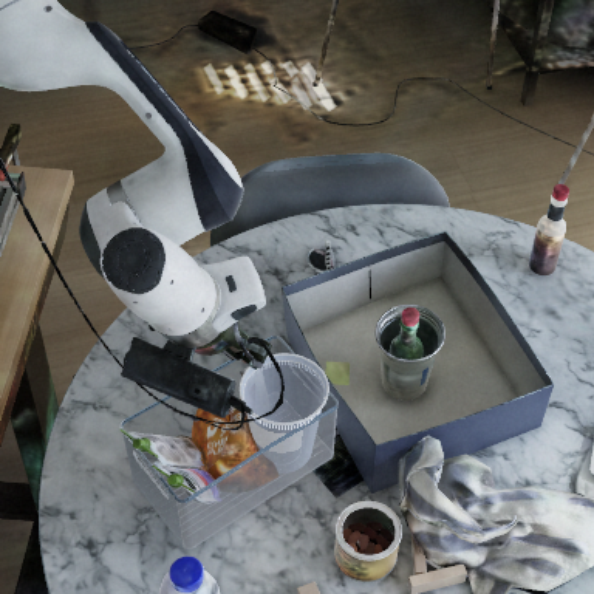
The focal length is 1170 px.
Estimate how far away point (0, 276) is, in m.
1.847
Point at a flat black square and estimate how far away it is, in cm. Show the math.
Pixel: (339, 477)
Edge pixels: (317, 476), (349, 454)
Size in the image = √((349 − 317)² + (476 − 454)²) = 39 px
Physical size ≈ 5.6 cm
Depth = focal length × physical size ÷ size in the image = 1170 × 5.6 ÷ 39 = 168.0 cm
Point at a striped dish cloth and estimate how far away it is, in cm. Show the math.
Pixel: (450, 532)
Edge pixels: (399, 495), (592, 567)
Size in the image = √((592 − 399)² + (567 − 495)²) = 206 px
Physical size ≈ 27.0 cm
Depth = focal length × physical size ÷ size in the image = 1170 × 27.0 ÷ 206 = 153.3 cm
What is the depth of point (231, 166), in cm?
129.8
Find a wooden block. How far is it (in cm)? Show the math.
Pixel: (452, 573)
Edge pixels: (408, 586), (467, 571)
Size in the image = √((467 − 408)² + (586 − 571)²) = 61 px
Physical size ≈ 7.9 cm
Depth = focal length × physical size ÷ size in the image = 1170 × 7.9 ÷ 61 = 151.5 cm
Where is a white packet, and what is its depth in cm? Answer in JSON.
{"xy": [180, 452], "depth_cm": 153.5}
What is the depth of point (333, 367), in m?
1.737
